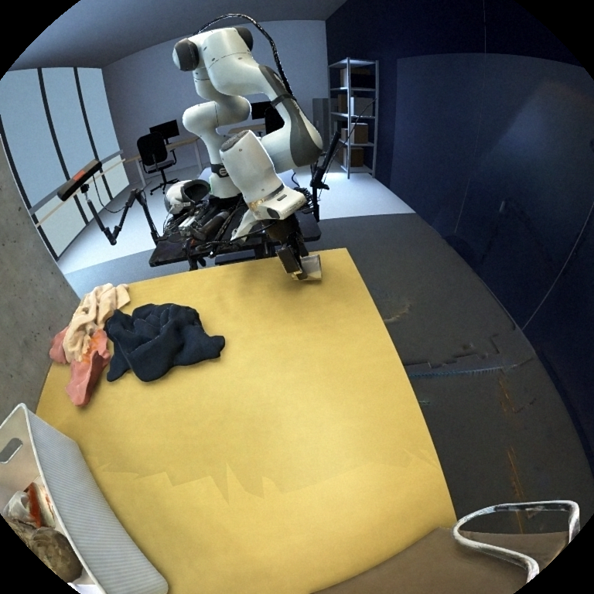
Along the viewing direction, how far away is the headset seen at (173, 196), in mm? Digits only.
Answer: 819
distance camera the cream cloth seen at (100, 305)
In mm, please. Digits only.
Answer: 557
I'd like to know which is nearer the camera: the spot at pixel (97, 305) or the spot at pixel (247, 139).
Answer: spot at pixel (247, 139)
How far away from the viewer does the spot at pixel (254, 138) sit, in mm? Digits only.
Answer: 406
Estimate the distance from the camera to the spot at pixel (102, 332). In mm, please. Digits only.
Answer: 514
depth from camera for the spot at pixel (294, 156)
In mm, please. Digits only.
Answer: 453
